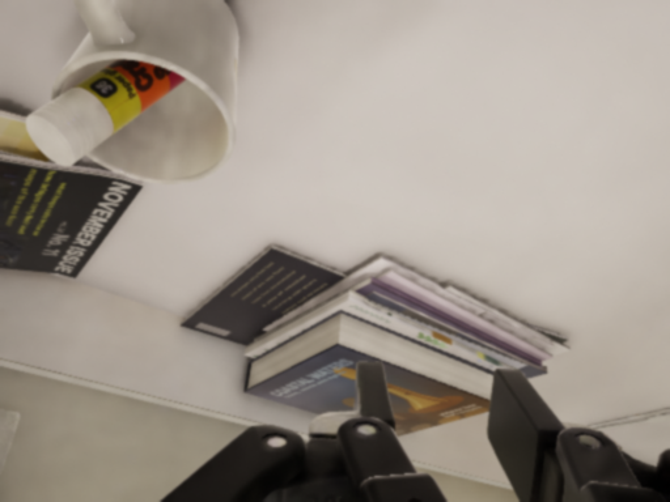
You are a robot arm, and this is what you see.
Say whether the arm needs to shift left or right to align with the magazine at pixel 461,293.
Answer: right
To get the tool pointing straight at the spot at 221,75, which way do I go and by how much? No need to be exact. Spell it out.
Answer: nine centimetres to the left, then ten centimetres up
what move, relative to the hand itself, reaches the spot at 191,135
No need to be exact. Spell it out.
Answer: twelve centimetres to the left, then seven centimetres up, then twenty-one centimetres forward
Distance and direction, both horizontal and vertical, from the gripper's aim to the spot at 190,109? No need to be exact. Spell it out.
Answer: twelve centimetres to the left, then nine centimetres up
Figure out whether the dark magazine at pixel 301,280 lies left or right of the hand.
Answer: left
